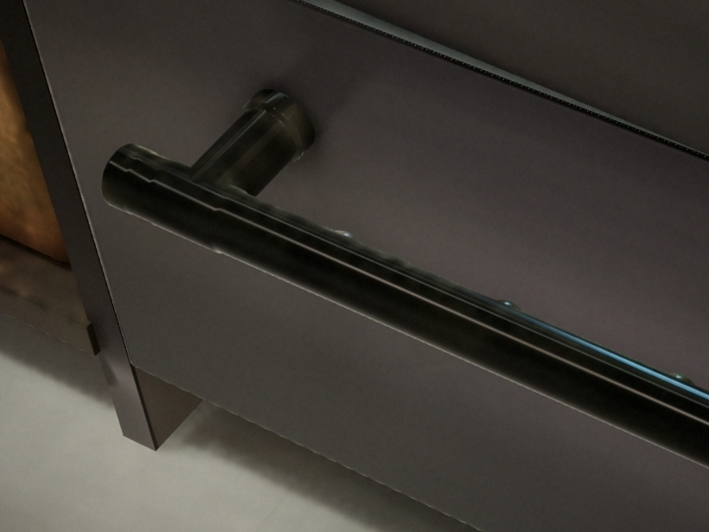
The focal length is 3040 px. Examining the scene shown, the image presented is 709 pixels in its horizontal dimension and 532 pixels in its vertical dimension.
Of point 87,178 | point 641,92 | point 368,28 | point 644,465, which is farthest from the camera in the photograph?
point 87,178

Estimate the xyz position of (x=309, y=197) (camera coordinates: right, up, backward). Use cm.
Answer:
(-1.1, 1.6, -71.3)

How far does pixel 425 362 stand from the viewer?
2.398ft

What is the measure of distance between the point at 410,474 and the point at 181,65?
0.13 m

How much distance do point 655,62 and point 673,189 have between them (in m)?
0.03

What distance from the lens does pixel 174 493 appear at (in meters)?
0.85

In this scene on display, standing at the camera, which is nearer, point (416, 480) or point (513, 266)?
point (513, 266)

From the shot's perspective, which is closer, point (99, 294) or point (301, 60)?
point (301, 60)

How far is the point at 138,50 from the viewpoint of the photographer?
0.71m

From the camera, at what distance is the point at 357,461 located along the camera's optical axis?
30.90 inches

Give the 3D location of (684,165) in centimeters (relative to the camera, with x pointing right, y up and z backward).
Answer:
(6.7, 2.0, -61.7)

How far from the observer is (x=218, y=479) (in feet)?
2.78

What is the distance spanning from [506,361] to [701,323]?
0.155ft

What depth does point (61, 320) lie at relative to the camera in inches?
32.82

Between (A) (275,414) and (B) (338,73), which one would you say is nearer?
(B) (338,73)

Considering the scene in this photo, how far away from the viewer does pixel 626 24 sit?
1.969 feet

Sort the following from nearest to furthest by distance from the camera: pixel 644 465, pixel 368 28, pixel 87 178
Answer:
pixel 368 28 → pixel 644 465 → pixel 87 178

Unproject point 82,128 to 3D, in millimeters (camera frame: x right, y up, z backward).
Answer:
(-68, 34, -756)

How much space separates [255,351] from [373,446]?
0.128ft

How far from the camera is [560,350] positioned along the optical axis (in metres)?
0.62

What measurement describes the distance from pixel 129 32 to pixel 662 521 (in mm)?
170

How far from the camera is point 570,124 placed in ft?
2.07

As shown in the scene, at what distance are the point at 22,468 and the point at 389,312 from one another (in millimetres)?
243
